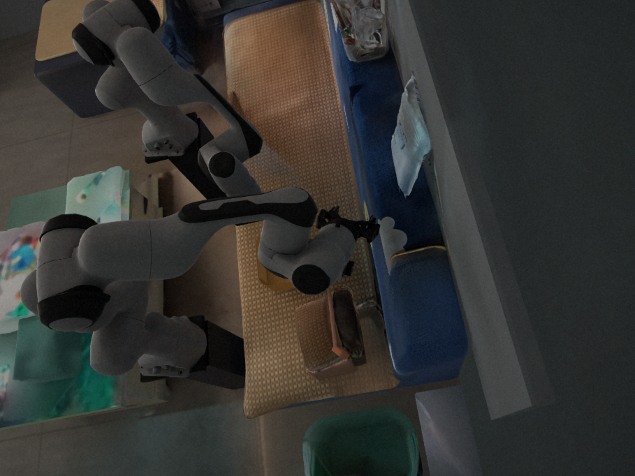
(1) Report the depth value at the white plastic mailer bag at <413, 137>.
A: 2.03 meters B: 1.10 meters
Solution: B
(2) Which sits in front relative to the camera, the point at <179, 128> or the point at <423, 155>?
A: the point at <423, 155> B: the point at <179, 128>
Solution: A
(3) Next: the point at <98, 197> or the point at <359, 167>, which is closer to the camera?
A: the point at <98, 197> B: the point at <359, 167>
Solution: B
